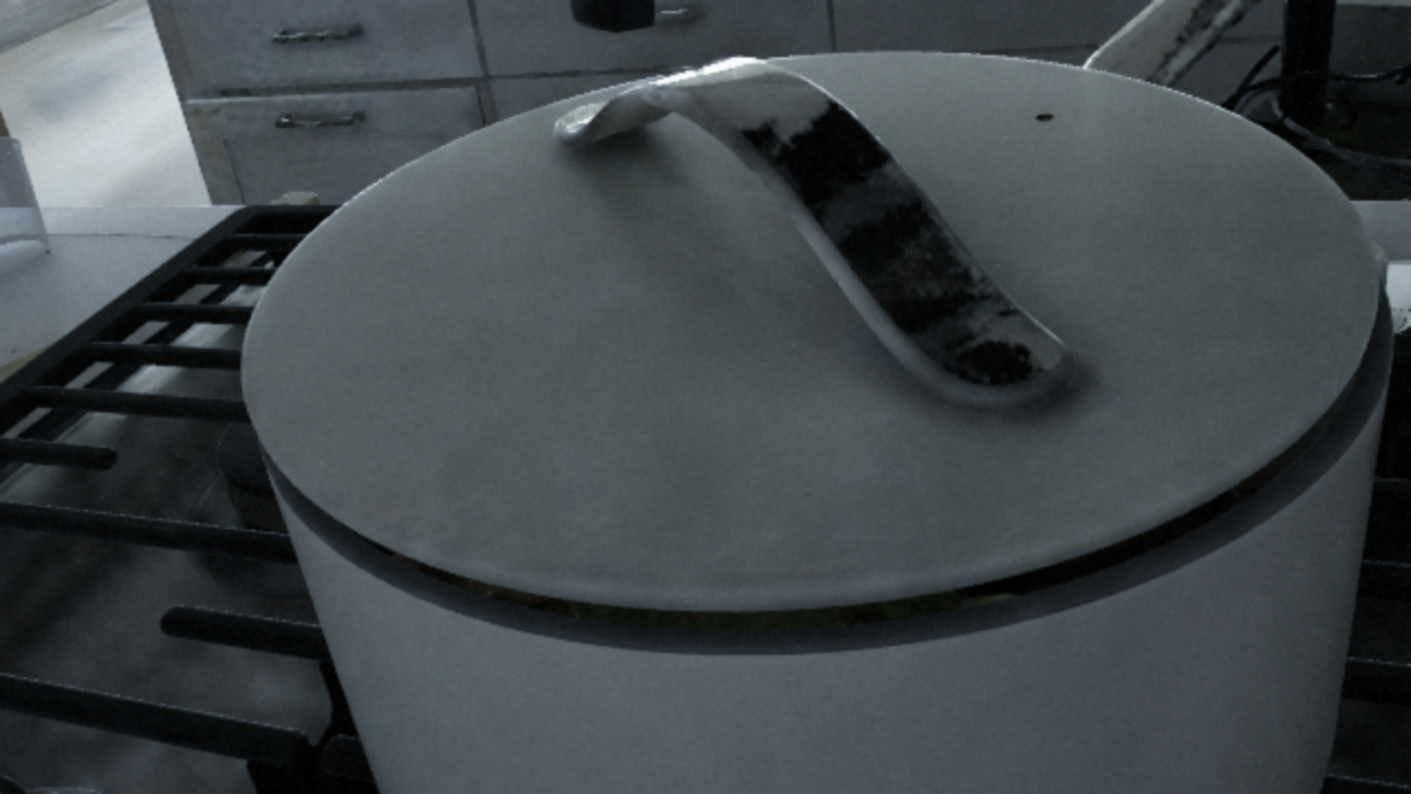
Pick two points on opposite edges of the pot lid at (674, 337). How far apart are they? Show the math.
Real span: about 18.5 cm
Opposite edges: (242, 356), (1377, 307)
Span in pixels = sqrt((1377 - 242)^2 + (356 - 307)^2) = 1136 px
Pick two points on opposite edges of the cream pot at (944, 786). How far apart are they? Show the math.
Real span: about 15.3 cm
Opposite edges: (377, 786), (1349, 644)
Span in pixels = sqrt((1349 - 377)^2 + (786 - 644)^2) = 982 px
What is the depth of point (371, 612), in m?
0.192
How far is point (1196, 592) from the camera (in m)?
0.162
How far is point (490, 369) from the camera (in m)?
0.216
